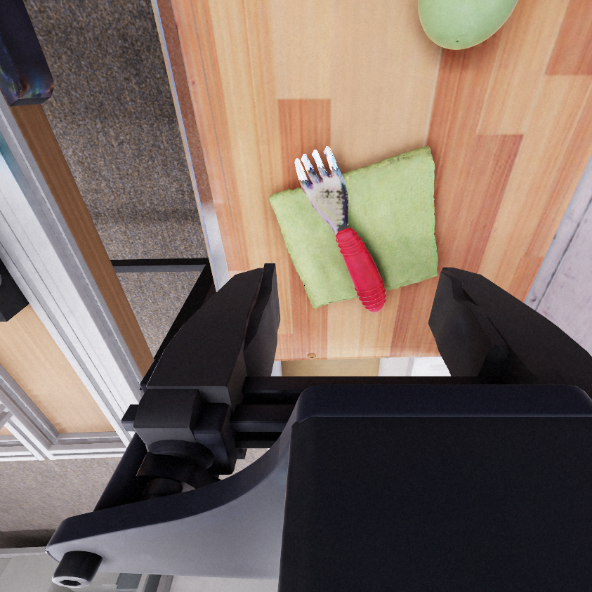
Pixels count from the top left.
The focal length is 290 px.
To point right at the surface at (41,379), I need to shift 294 millimeters to the left and 197 millimeters down.
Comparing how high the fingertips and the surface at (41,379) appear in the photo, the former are higher.
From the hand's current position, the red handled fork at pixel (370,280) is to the right.
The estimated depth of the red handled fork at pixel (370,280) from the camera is 210 millimeters.
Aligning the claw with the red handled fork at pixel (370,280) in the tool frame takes 24 millimeters to the right and 60 millimeters down.
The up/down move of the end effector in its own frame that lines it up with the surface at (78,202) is 16 millimeters down.
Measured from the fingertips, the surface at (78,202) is 237 millimeters away.
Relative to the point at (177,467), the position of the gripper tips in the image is higher.
